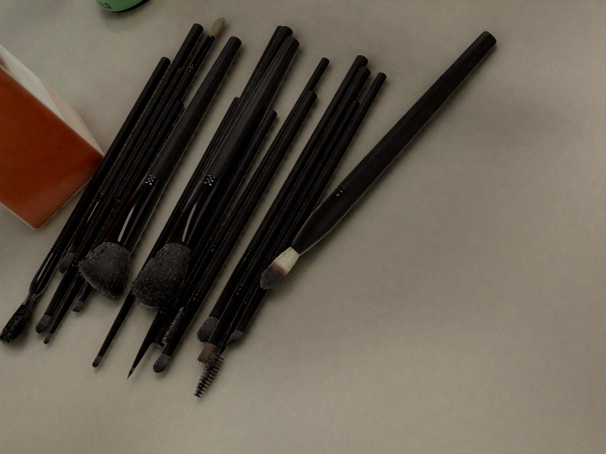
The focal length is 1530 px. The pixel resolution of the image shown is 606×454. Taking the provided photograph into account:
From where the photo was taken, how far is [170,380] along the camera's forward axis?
2.679 ft

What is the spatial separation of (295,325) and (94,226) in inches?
7.68

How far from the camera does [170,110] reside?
3.117ft

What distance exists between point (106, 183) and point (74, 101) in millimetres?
115

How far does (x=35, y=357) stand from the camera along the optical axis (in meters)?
0.900

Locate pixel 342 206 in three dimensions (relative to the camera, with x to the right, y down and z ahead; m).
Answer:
(0.020, -0.011, 0.797)

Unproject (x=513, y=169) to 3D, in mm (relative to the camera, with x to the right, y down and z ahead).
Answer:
(103, -28, 751)

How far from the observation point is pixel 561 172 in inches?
28.75

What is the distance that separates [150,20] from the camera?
103.4 cm

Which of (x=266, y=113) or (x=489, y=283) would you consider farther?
(x=266, y=113)

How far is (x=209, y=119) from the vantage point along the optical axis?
929mm

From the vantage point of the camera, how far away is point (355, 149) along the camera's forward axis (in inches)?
32.72

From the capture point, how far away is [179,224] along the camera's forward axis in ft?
2.820

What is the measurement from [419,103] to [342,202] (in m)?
0.066

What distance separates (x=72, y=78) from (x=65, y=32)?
56 mm

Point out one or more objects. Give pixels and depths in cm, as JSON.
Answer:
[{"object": "black foundation brush", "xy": [334, 201], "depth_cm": 79.7}, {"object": "small black fan brush", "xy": [34, 289], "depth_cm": 92.5}, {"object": "black powder brush", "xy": [160, 268], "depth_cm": 84.3}, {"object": "black makeup brush", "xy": [214, 221], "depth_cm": 86.0}, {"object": "black angled blush brush", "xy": [113, 278], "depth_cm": 87.5}, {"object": "thin black angled brush", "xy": [344, 142], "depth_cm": 83.1}]

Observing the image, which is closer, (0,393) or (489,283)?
(489,283)

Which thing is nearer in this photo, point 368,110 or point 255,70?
point 368,110
